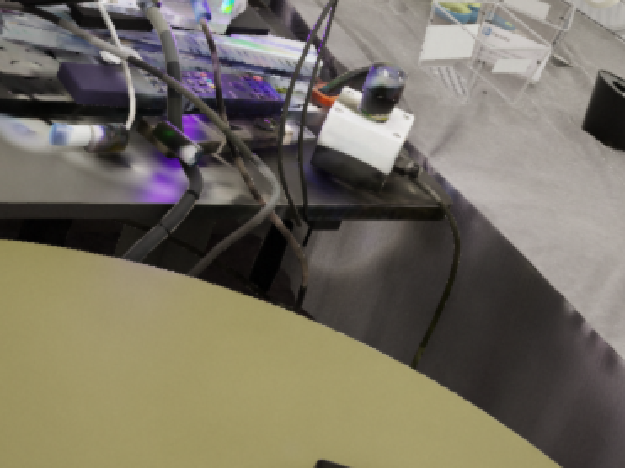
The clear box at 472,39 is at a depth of 2.06 meters.
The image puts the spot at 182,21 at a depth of 1.86 meters.
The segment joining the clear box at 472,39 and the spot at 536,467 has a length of 0.61 meters.
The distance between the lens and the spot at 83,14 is 1.80 meters.
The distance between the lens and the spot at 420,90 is 2.09 meters.
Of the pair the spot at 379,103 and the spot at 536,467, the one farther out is the spot at 379,103.
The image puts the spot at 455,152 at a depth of 1.99 meters.
